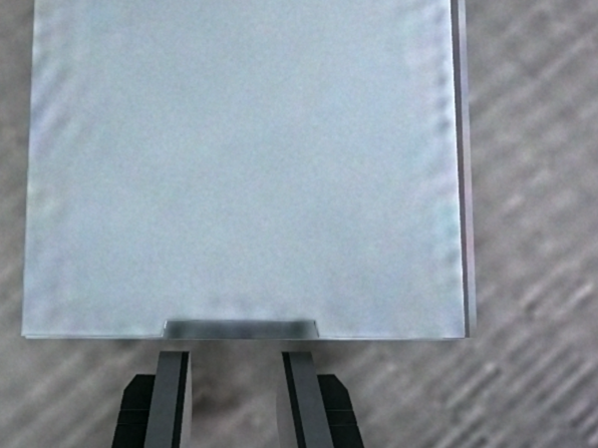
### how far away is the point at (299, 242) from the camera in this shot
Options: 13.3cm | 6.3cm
13.3cm

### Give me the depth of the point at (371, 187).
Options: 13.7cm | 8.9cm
13.7cm

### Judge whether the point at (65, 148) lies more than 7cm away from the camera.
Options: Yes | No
Yes

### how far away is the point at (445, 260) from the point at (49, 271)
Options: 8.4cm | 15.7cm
8.4cm

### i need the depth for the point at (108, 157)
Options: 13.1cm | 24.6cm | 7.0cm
13.1cm

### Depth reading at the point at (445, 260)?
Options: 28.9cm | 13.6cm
13.6cm

